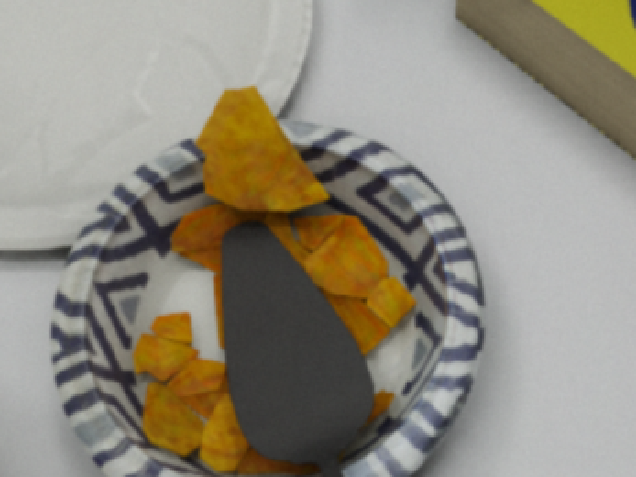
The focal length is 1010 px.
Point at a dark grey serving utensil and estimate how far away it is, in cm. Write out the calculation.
Pixel: (292, 354)
Edge pixels: (236, 418), (373, 404)
Apparent span = √((373 - 236)² + (418 - 404)²) = 138 px
Real span ≈ 4.6 cm
Distance = focal length · real span / apparent span = 1010 · 4.6 / 138 = 33.7 cm
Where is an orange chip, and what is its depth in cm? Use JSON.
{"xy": [176, 360], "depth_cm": 37.1}
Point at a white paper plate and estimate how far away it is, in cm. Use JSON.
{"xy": [15, 52], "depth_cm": 44.6}
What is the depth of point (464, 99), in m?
0.43
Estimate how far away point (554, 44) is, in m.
0.40
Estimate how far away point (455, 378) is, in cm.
33.4
